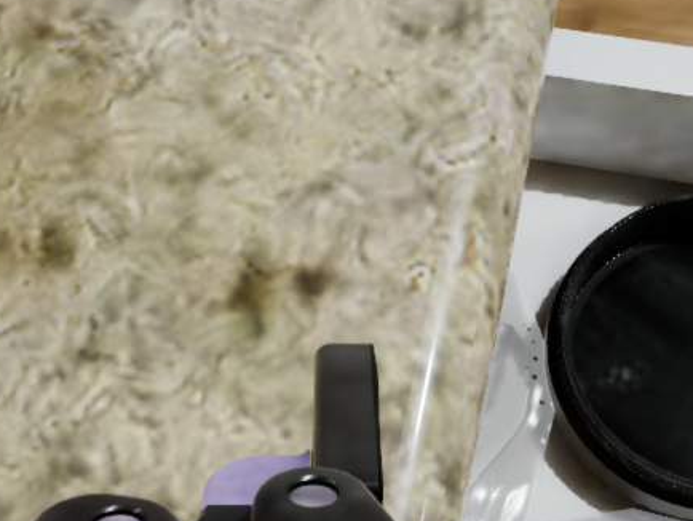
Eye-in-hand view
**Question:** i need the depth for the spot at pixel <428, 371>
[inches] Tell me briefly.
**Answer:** The depth of the spot at pixel <428, 371> is 10.3 in.

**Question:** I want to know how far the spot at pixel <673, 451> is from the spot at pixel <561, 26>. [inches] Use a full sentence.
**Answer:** The straight-line distance between the spot at pixel <673, 451> and the spot at pixel <561, 26> is 37.8 in.

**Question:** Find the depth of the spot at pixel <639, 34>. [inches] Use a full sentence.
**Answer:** The camera sees the spot at pixel <639, 34> at a depth of 50.0 in.

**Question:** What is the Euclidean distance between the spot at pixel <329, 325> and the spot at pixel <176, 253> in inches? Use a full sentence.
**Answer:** From the spot at pixel <329, 325> to the spot at pixel <176, 253> it is 1.5 in.

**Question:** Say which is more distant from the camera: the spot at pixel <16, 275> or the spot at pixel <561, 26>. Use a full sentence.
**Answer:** Measured from the camera, the farther of the spot at pixel <16, 275> and the spot at pixel <561, 26> is the spot at pixel <561, 26>.

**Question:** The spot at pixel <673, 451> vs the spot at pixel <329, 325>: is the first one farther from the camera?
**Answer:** Yes.

